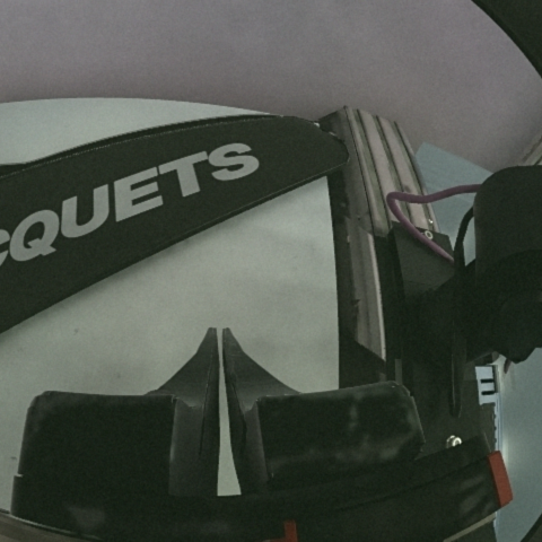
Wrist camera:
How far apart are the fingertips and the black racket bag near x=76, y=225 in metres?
Close to 0.159 meters.

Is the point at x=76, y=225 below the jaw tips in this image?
No.

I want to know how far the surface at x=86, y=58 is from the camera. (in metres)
Roughly 0.332 meters.

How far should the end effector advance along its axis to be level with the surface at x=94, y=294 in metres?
I'd say 0.057 meters.

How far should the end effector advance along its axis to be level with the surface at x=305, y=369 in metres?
Around 0.006 meters forward.

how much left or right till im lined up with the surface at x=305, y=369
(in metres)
It's 0.055 meters to the right.

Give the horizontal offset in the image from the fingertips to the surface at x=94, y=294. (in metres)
0.089 meters to the left, approximately.

